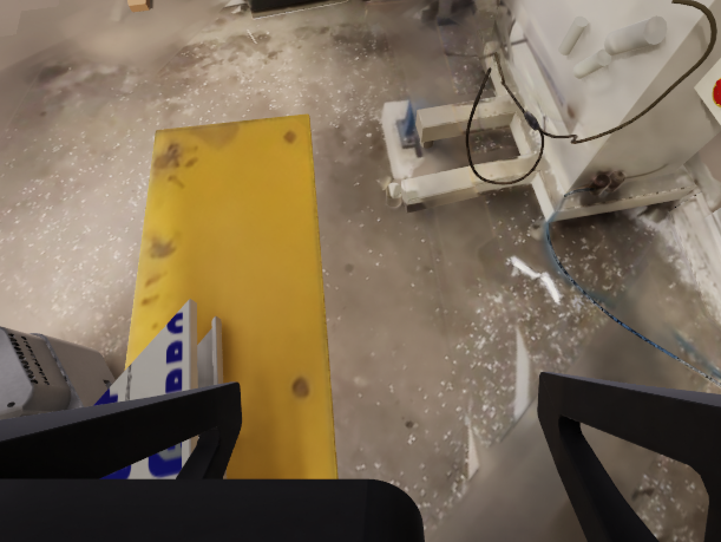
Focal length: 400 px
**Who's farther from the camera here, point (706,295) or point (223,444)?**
point (706,295)

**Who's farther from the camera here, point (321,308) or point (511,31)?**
point (511,31)

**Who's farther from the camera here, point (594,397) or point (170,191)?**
point (170,191)

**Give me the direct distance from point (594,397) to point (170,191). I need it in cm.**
29.4

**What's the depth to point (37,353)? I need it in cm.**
92.5

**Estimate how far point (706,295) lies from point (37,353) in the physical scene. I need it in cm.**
174.7

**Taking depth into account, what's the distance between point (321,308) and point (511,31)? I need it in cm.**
136.5

